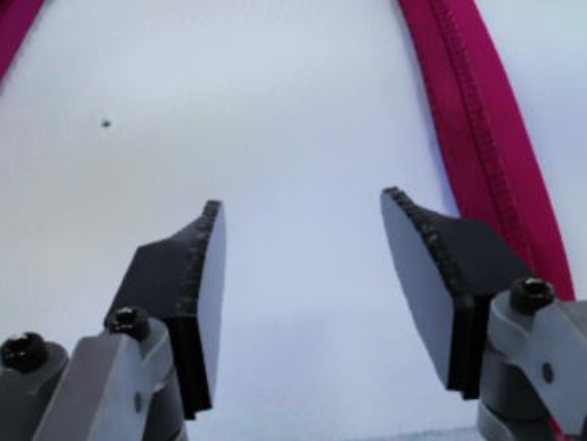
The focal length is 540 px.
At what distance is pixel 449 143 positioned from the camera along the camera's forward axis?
0.612 ft

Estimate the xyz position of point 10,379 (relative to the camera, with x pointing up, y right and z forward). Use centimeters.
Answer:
(-1.7, -3.1, 5.8)

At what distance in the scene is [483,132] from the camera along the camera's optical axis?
0.613 ft

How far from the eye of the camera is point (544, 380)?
6.5 cm

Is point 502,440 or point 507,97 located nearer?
point 502,440

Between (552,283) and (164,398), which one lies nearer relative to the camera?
(164,398)

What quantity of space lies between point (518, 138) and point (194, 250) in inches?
5.31

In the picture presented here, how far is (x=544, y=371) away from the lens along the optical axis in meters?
0.064

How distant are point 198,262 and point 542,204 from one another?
13.0cm

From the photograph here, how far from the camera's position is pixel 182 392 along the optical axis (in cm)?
8.4

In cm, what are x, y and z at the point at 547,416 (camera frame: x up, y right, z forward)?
(-2.8, 3.6, 7.7)

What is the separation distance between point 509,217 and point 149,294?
0.420 feet

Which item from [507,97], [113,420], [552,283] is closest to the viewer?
[113,420]

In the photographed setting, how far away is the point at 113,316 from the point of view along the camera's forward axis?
7.2 cm

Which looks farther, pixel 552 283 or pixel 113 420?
pixel 552 283

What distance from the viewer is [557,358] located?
0.201 ft

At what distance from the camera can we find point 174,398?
0.076 meters

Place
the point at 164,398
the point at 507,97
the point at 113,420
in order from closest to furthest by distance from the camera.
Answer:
1. the point at 113,420
2. the point at 164,398
3. the point at 507,97

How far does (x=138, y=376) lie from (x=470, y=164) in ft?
0.482

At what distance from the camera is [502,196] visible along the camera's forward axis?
178mm

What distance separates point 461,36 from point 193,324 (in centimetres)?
16.7

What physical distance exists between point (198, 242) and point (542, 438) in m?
0.062

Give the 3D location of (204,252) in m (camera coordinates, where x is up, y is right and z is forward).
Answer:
(-0.006, -0.015, 0.093)
